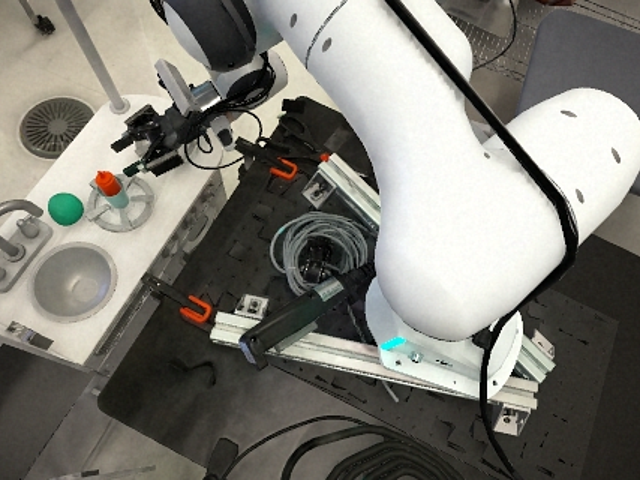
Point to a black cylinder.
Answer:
(299, 317)

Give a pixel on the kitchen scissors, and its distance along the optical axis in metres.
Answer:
(306,137), 0.864 metres

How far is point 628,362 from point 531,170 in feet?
1.965

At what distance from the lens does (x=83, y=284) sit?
1.078 m

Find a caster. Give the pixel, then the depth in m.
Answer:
[320, 249], 0.748 m

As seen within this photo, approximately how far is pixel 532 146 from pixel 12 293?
1.000 meters

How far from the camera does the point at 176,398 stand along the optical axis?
709mm

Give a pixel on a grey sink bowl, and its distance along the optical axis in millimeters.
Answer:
(75, 276), 1080 millimeters

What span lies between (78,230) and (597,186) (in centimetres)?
98.7

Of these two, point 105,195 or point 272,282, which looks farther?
point 105,195

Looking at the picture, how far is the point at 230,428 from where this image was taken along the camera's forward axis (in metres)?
0.699

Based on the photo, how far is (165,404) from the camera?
70.5 cm

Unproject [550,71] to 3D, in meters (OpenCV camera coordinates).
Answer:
(0.583, -0.426, 1.247)

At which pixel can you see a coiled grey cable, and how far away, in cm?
[340,221], 79.2 cm

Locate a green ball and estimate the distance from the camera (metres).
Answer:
(66,206), 1.013 metres

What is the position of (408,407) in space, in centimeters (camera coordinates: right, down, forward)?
(12.6, 23.8, 71.2)

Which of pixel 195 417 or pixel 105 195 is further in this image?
pixel 105 195

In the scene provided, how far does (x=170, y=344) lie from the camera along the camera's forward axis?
735 mm

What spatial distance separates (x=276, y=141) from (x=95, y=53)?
0.436 m

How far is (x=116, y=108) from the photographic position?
1.158 meters

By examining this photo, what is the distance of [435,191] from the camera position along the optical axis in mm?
337

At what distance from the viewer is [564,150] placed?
352mm

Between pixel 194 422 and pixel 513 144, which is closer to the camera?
pixel 513 144
